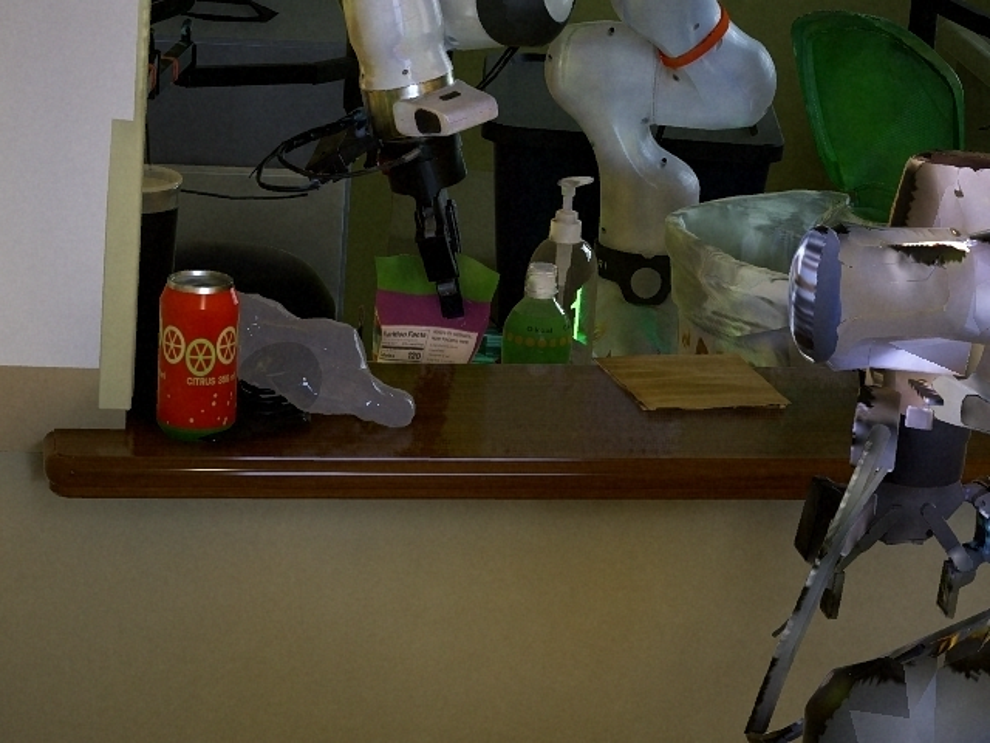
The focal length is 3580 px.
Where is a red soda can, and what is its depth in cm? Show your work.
Pixel: (184, 321)
Opposite edges: (195, 441), (200, 269)
Apparent span = √((200 − 195)² + (441 − 269)²) = 172 px
Physical span ≈ 14.4 cm
Distance from the camera = focal length × physical span ÷ apparent span = 3580 × 14.4 ÷ 172 = 299.7 cm
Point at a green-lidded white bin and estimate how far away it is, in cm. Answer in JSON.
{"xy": [856, 78], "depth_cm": 358.9}
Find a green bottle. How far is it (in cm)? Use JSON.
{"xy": [523, 332], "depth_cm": 337.9}
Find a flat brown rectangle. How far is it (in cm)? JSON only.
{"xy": [729, 389], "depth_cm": 319.0}
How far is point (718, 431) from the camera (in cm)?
308.9
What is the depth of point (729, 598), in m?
3.121
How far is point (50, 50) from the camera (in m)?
2.903
